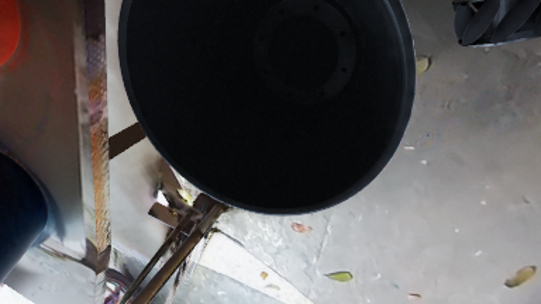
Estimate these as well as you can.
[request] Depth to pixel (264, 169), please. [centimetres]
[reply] 41 centimetres
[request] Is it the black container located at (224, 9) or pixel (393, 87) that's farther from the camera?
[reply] The black container located at (224, 9)
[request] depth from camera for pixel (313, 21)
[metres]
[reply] 0.43 metres
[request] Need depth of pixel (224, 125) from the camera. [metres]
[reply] 0.45 metres
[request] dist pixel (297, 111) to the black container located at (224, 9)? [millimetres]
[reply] 180 millimetres
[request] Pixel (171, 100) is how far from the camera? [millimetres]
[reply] 401 millimetres
